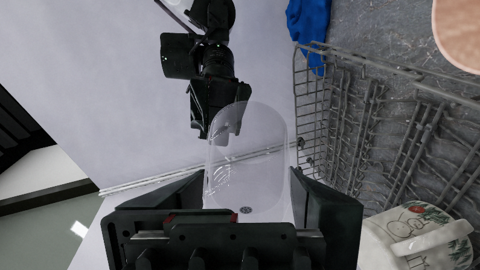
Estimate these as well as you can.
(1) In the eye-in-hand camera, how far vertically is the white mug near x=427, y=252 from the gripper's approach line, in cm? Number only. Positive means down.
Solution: 10.5
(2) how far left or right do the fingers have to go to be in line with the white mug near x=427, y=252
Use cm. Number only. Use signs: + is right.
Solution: 22.2
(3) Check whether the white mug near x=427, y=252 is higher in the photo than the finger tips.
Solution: no
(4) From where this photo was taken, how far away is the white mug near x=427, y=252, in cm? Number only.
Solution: 24.2
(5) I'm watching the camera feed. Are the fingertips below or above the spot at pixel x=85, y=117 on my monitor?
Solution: below
